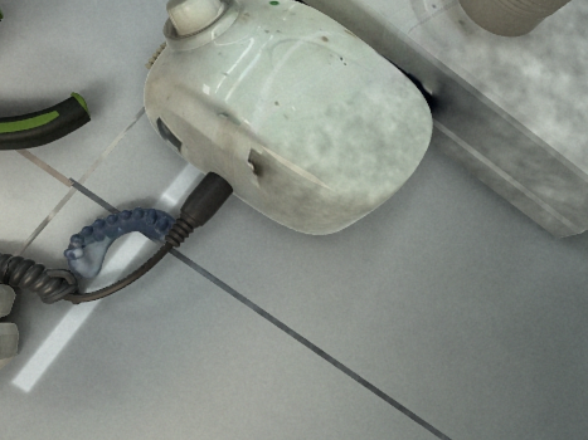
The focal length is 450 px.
The z-distance from the camera to the dark blue dental model at (87, 245) is 23 centimetres.
The estimated depth of the coiled dark grey cord at (1, 265) from the camera is 21 centimetres.
The black cable plug at (213, 185) has a depth from the camera of 24 centimetres.
The spot at pixel (480, 120) is more remote from the camera than the off-white rounded container at (286, 112) by 5 centimetres.
The depth of the spot at pixel (296, 248) is 27 centimetres.
Judging by eye, the spot at pixel (175, 337) is 24 centimetres from the camera.
Comparing the spot at pixel (220, 83) and the spot at pixel (271, 272), the smaller distance from the camera belongs to the spot at pixel (220, 83).
The depth of the spot at pixel (234, 111) is 21 centimetres.
